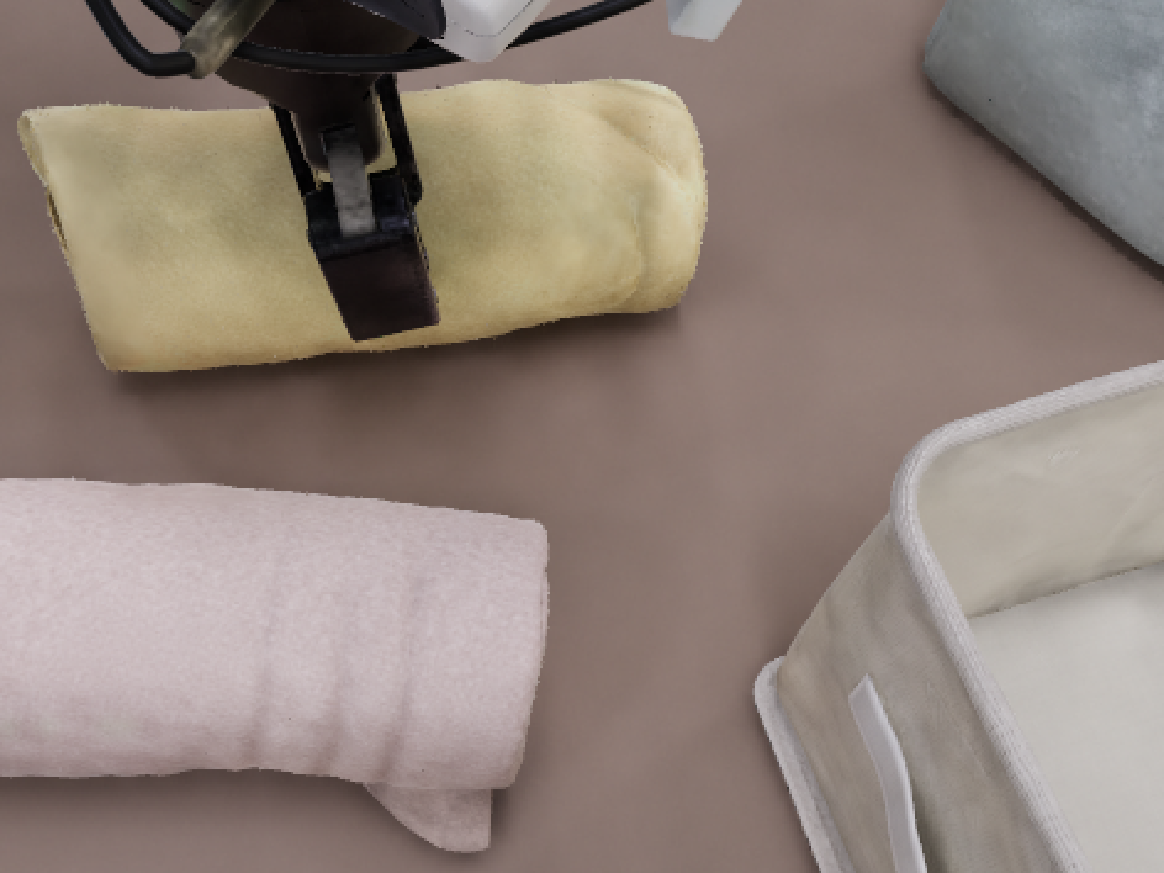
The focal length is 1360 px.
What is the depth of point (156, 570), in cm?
37.6
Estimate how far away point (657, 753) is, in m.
0.449
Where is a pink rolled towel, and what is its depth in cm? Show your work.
Location: (33, 595)
Edges: (120, 776), (156, 483)
Apparent size = sqrt((156 - 120)**2 + (776 - 483)**2) = 295 px
Real size ~ 8.6 cm
Depth = focal length * real size / apparent size = 1360 * 8.6 / 295 = 39.6 cm
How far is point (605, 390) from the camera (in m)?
0.510
